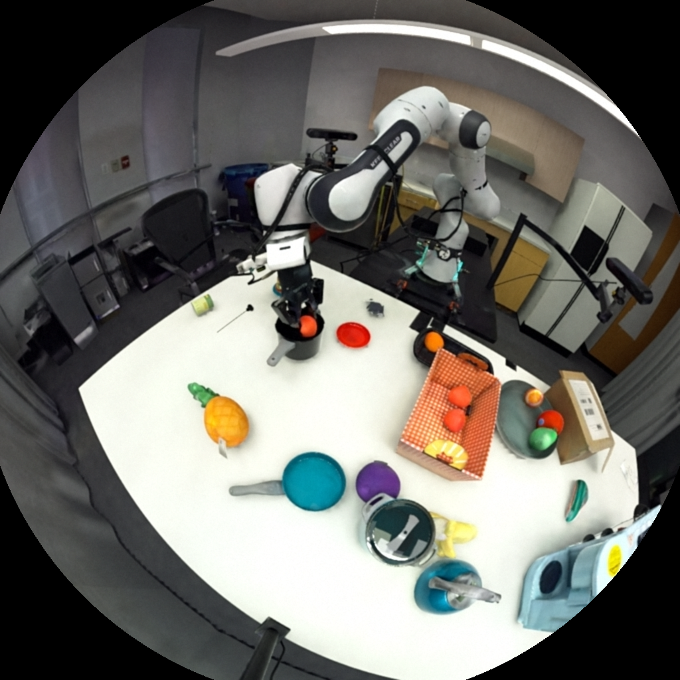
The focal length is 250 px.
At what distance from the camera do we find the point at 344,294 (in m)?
0.81

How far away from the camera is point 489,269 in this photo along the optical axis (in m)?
1.18

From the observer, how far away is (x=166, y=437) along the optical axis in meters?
0.41

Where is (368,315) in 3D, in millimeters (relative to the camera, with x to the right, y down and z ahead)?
(85, -73, 750)

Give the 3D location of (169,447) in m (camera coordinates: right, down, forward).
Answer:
(-0.352, 0.222, 0.396)

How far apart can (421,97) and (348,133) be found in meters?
0.39

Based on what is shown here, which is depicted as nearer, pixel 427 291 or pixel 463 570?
pixel 463 570

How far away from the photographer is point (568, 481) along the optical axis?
0.41 metres

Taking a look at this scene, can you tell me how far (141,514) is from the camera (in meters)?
0.74

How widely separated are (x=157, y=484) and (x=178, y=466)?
64mm

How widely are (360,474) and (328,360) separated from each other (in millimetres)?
296

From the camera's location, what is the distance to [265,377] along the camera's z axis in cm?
55.5

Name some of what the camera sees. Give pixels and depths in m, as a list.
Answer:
- teal frying pan (317,471): 0.423 m
- teal pot (368,515): 0.313 m
- orange checkered box (451,449): 0.359 m
- teal kettle (431,580): 0.255 m
- black office chair (196,264): 1.280 m
- brown cardboard box (582,408): 0.446 m

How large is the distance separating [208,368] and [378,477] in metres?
0.45

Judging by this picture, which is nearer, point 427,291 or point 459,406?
point 459,406

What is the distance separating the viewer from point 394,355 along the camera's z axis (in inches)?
25.69

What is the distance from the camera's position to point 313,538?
1.102ft

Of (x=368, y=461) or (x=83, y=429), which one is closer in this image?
(x=368, y=461)
